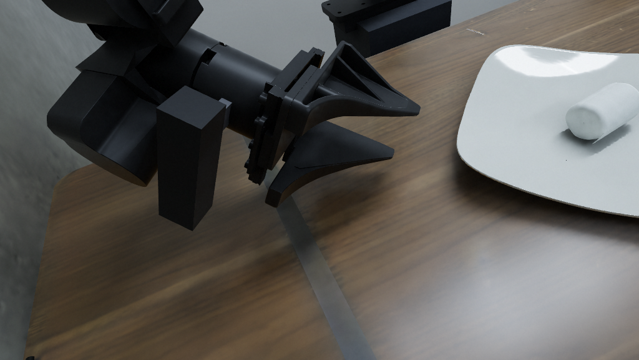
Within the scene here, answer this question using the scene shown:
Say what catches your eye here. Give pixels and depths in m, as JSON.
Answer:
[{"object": "white bandage roll", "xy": [604, 118], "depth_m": 0.299}]

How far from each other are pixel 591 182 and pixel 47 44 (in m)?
0.710

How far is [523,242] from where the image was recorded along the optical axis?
278 millimetres

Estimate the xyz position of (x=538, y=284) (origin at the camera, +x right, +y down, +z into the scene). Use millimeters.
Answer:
(148, 71, 255)

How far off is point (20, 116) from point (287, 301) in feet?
1.225

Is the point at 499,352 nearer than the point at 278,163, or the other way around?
the point at 499,352

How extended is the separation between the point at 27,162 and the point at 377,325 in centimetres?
39.1

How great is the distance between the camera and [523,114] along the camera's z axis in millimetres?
359

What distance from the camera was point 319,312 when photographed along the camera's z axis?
0.883 ft

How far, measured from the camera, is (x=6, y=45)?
452 millimetres

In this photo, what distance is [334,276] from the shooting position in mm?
286

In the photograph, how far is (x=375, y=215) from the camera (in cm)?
31.8

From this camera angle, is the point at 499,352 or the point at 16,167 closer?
the point at 499,352

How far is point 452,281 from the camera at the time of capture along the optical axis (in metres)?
0.267

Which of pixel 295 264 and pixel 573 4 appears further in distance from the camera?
pixel 573 4

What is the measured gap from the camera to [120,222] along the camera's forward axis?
368 millimetres

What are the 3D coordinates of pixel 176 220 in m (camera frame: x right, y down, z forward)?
(-0.094, 0.027, 0.248)

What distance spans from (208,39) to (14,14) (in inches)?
16.50
